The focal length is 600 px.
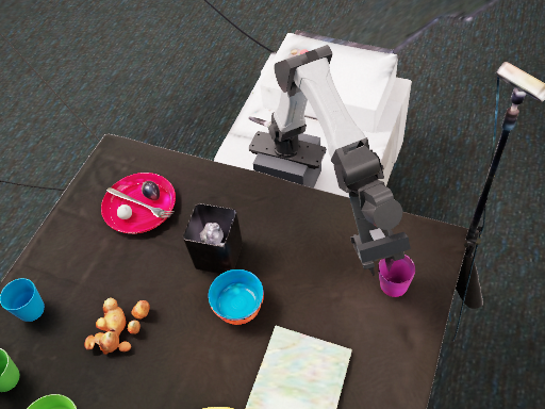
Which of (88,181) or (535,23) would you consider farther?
(535,23)

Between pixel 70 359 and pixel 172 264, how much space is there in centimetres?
30.0

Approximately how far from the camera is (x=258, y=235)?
142.6cm

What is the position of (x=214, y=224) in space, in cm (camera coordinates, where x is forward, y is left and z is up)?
(137.3, 13.3, -4.5)

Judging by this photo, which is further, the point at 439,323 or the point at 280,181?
the point at 280,181

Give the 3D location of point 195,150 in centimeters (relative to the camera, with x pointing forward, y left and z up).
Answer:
(236.1, 30.5, 21.2)

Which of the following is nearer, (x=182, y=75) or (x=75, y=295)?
(x=75, y=295)

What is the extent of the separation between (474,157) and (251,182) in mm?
1077

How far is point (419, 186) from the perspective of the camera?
2169 millimetres

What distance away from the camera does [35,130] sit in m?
2.501

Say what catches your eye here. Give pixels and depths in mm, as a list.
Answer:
- blue cup (20, 299): 1346 mm
- silver fork (157, 211): 1470 mm
- blue bowl (233, 301): 1311 mm
- black bin (207, 251): 1296 mm

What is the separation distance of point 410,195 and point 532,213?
416 millimetres

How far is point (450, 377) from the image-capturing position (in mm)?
1751

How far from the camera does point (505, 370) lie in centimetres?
175.1

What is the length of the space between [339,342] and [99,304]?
54.3cm

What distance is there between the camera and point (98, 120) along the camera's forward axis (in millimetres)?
2504

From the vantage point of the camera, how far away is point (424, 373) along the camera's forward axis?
119.9cm

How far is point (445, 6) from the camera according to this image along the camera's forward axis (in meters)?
2.766
